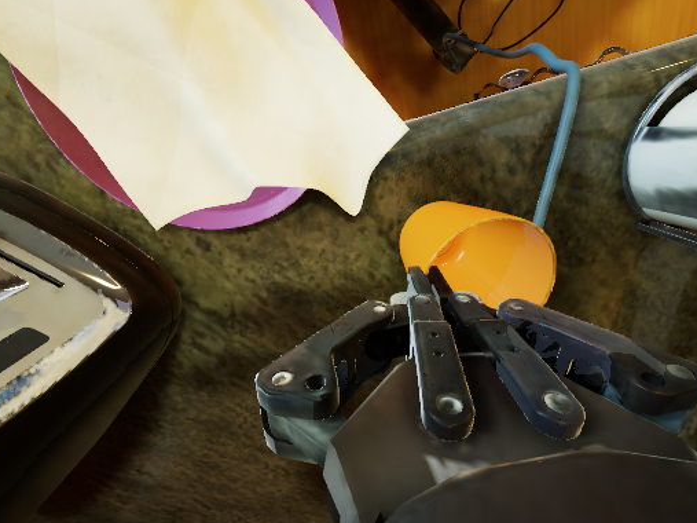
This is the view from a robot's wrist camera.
Q1. Let me know whether point (99,503) is farther from the camera than 0.8 m. (yes/no)
A1. No

Q2. How much deeper does point (521,63) sit in the image than point (158,191), in m?
A2. 0.819 m

Q3. If you measured from the camera, would point (90,465) or point (657,149) be closer?
A3. Point (657,149)

Q4. Need depth of the blue cable at pixel (569,110) from the camera. Answer in m.
A4. 0.220 m

Q5. In this picture, how far from the camera is point (601,47), in m?
A5. 1.030 m

